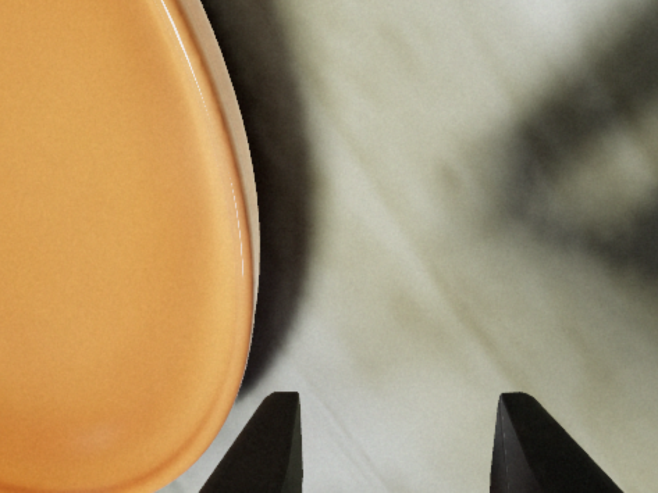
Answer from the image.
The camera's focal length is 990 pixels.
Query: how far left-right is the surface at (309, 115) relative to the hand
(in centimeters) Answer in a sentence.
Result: I need to move sideways to line up with the surface at (309, 115), and the move is 1.0 cm to the left.
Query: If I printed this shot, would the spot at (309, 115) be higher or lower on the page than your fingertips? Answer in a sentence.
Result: The spot at (309, 115) is higher in the shot.
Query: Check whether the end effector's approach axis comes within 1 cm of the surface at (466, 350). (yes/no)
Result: No
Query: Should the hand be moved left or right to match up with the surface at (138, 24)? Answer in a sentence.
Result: To center on the surface at (138, 24), the arm must translate left.
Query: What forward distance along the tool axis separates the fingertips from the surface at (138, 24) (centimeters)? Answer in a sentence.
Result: To be level with the surface at (138, 24), the gripper must still advance 4.9 cm.
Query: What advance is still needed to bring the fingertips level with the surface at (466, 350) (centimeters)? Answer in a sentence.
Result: Measured along the approach axis, the fingertips are short of the surface at (466, 350) by 3.5 cm.
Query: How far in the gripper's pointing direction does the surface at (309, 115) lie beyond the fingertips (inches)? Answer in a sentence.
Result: Moving straight along its axis, the tool tip reaches the level of the surface at (309, 115) after 1.8 in.
